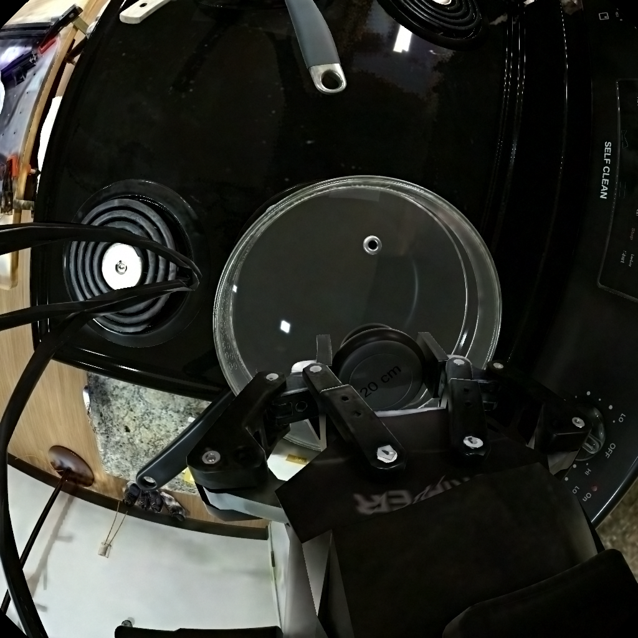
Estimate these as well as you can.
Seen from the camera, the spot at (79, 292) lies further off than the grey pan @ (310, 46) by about 10 cm.
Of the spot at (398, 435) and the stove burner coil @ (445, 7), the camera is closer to the spot at (398, 435).
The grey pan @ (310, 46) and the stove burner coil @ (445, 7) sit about 27 cm from each other.
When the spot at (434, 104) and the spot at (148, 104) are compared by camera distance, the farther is the spot at (434, 104).
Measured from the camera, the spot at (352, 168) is 29 cm away.
